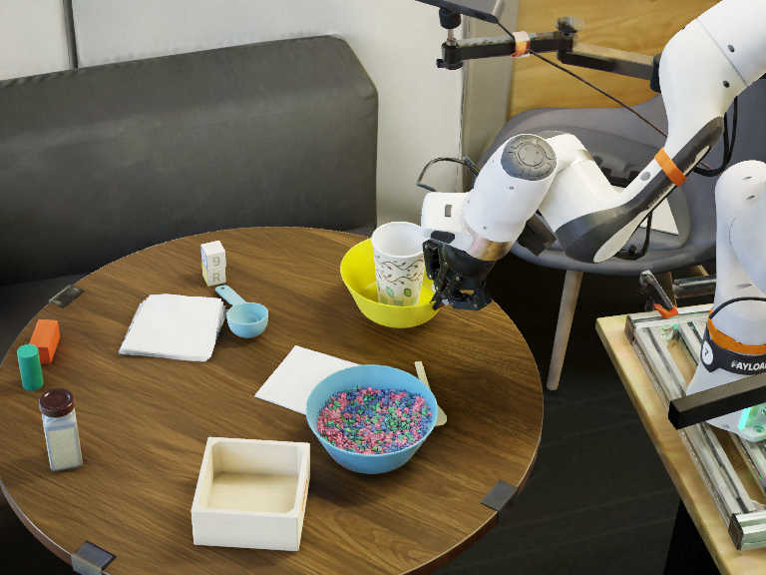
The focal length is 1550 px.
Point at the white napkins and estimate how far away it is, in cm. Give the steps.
Position in the image: (151, 331)
Endpoints: (131, 322), (220, 331)
Apparent span = sqrt((220 - 131)**2 + (331 - 322)**2) = 89 px
True span ~ 12.9 cm
Distance from the camera = focal length * true span / apparent span = 1550 * 12.9 / 89 = 224.7 cm
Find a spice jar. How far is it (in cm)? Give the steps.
Position in the image: (67, 443)
Endpoints: (46, 442), (78, 437)
Apparent span = sqrt((78 - 46)**2 + (442 - 437)**2) = 32 px
True span ~ 4.2 cm
Distance from the camera = focal length * true span / apparent span = 1550 * 4.2 / 32 = 203.4 cm
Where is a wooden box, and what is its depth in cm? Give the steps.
Position in the image: (244, 475)
Endpoints: (195, 490), (307, 497)
Apparent span = sqrt((307 - 195)**2 + (497 - 490)**2) = 112 px
True span ~ 14.1 cm
Distance from the camera = focal length * true span / apparent span = 1550 * 14.1 / 112 = 195.1 cm
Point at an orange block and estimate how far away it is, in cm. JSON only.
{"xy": [50, 330], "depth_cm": 221.5}
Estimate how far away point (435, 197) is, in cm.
205.5
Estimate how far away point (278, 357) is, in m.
2.227
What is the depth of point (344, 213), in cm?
356.4
